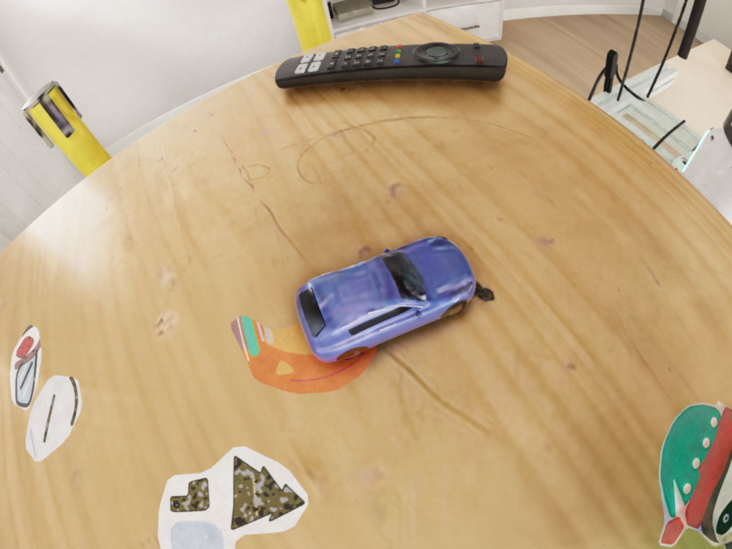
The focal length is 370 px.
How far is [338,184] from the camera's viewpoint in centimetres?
18.3

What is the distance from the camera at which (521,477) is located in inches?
4.17

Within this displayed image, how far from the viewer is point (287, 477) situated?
0.117m

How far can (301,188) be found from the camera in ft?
0.610

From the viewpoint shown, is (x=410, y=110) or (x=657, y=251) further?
(x=410, y=110)

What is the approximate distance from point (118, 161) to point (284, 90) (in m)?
0.148

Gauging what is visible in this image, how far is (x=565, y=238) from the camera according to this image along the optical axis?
14.9 centimetres

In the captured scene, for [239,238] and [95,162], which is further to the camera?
[95,162]

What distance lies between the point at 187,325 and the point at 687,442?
0.224 m

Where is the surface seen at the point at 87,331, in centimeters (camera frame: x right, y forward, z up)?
(-15.7, 16.3, -3.2)

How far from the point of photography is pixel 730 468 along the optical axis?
0.271ft

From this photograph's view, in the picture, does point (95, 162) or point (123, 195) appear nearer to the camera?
point (123, 195)

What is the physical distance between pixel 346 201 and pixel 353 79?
0.106 metres

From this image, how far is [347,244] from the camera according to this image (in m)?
0.164

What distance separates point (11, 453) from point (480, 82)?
0.391 meters

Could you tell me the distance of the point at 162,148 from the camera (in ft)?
0.766

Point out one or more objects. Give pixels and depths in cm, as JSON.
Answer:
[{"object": "black remote control", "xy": [484, 58], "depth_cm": 20.0}, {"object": "blue toy car", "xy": [355, 316], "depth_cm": 12.1}]

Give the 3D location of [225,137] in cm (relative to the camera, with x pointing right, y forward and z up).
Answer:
(-9.5, 22.3, 9.3)
